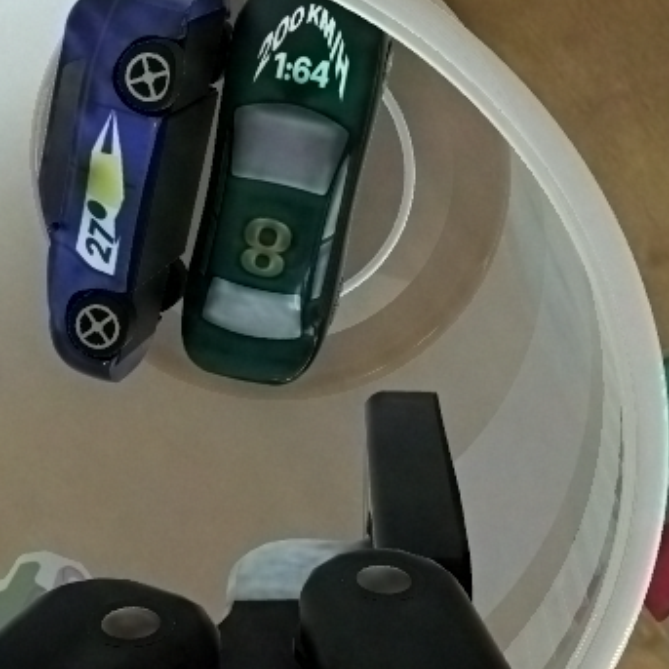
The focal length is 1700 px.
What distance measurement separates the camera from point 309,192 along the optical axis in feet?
0.936

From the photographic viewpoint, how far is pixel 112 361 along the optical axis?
0.946 feet

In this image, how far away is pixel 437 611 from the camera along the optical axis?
0.388ft

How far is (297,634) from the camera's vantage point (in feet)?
0.409

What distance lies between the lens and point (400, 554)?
0.126 m

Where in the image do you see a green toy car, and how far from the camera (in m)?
(272, 328), 0.301 m

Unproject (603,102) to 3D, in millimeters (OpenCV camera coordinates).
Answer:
(47, -41, 300)

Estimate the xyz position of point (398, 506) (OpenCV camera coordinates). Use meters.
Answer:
(0.005, 0.014, 0.140)

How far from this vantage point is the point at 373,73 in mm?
286

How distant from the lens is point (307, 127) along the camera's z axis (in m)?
0.287

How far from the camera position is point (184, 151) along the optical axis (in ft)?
0.944
